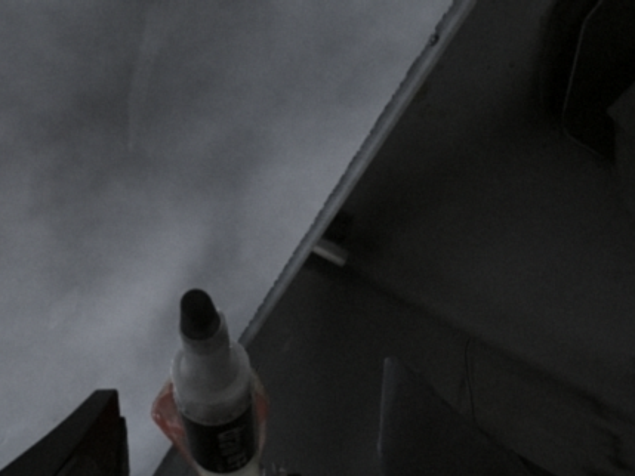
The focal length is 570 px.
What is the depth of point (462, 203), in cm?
101.8
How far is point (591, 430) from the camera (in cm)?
127.4
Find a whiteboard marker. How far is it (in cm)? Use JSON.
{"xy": [224, 457], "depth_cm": 11.2}
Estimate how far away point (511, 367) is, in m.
1.229
